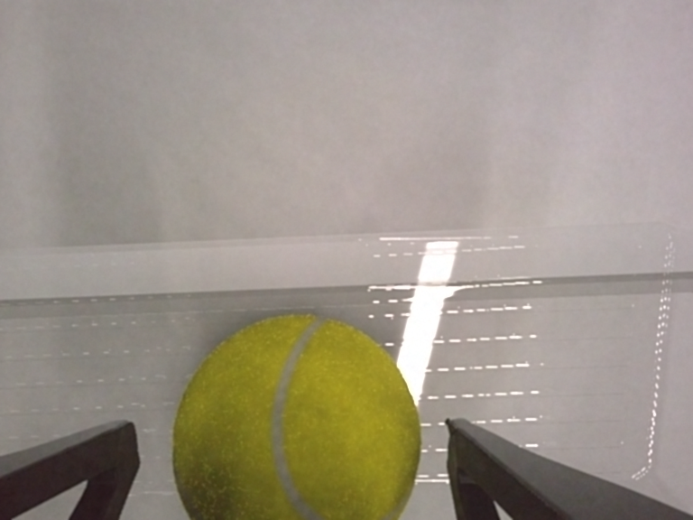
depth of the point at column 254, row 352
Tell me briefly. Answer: The distance between the lens and the point at column 254, row 352 is 0.127 meters.
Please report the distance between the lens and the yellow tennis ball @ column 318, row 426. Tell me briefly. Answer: Looking through the camera, the yellow tennis ball @ column 318, row 426 is about 0.115 meters away.
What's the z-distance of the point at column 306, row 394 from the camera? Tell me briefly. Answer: The point at column 306, row 394 appears at a camera distance of 0.118 meters.
